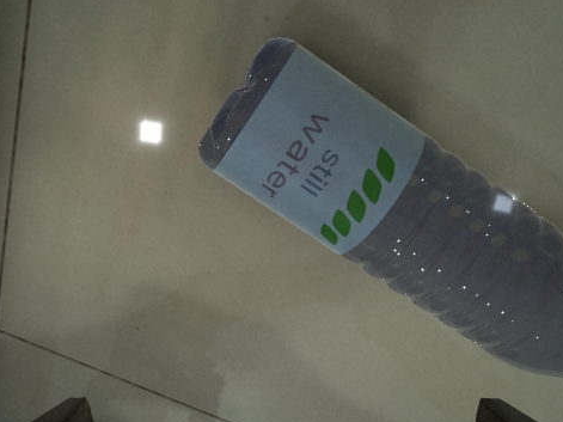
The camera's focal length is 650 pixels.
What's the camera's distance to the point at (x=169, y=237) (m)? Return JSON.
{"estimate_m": 0.435}
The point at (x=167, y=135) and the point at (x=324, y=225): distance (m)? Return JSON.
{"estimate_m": 0.132}
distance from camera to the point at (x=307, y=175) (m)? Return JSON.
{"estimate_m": 0.301}
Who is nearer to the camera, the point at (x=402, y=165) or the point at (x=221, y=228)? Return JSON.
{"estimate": "point at (x=402, y=165)"}
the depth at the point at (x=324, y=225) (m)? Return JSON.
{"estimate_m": 0.315}
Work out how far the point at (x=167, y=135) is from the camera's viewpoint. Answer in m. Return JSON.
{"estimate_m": 0.395}
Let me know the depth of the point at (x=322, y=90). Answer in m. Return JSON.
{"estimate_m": 0.301}
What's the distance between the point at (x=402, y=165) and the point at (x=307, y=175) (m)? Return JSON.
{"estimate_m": 0.045}
